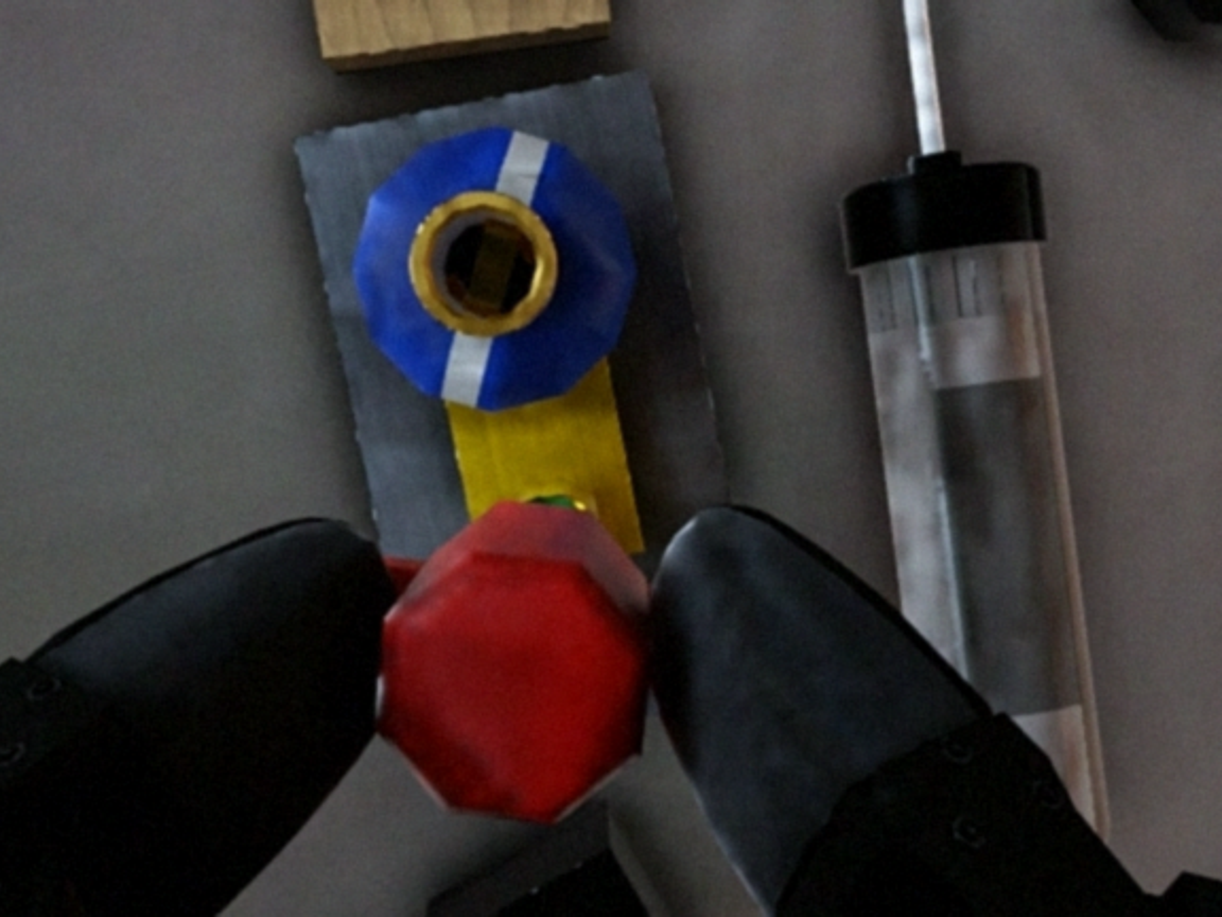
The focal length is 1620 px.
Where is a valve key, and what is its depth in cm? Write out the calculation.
Position in the image: (520, 646)
Opposite edges: (382, 654), (650, 668)
Size in the image = √((650 - 382)² + (668 - 654)²) = 268 px
Actual size ≈ 2.2 cm
Distance = focal length × actual size / size in the image = 1620 × 2.2 / 268 = 13.3 cm
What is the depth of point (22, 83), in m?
0.33
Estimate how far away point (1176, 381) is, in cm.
34.3
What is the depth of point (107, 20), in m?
0.33
